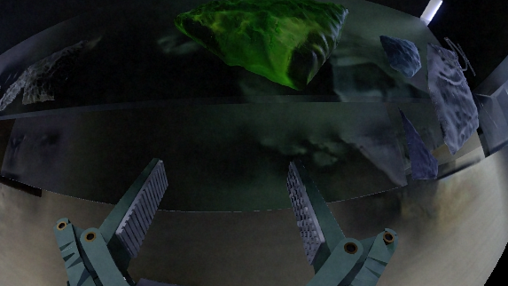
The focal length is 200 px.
Distance from the claw tips to the dark blue-grey chunk near column 410, row 65 is estimated at 34 cm.
The approach depth from the fingertips to the rough angular chunk near column 51, row 78 is about 13 cm.
To land the fingertips on the grey jagged slab near column 449, row 107, translate the gripper 39 cm to the right, 3 cm up and 9 cm forward.
The green jagged chunk near column 299, row 32 lies ahead of the gripper tips, along the gripper axis, by 7 cm.
Before approaching the green jagged chunk near column 299, row 32, the arm must first move 7 cm to the right and 10 cm up.
Looking through the wrist camera, the vertical separation between the gripper's forward line and the rough angular chunk near column 51, row 78 is 7 cm up.
